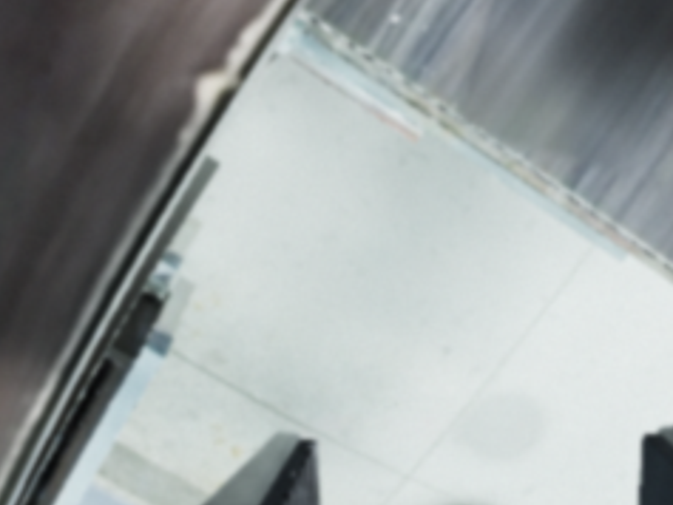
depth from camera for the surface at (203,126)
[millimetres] 116
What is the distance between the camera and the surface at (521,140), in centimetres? 22.7
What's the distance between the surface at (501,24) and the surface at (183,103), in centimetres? 13.5
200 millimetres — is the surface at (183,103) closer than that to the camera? Yes.
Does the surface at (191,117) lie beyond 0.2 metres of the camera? No.
